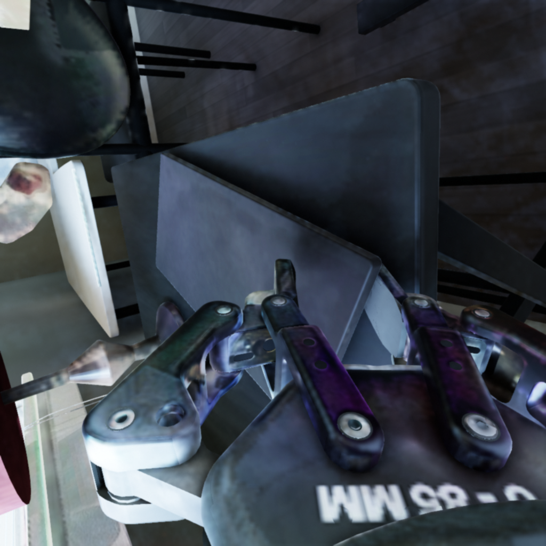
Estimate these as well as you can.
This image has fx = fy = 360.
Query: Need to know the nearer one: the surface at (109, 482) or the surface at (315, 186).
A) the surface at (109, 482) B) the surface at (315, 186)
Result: A
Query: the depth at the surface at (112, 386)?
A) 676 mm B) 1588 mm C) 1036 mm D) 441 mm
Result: A
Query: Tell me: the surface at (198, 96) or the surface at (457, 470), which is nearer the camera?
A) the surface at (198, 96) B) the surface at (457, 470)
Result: B
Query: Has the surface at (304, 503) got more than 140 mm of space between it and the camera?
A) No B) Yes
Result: A
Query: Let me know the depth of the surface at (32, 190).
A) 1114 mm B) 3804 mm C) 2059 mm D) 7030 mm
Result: A
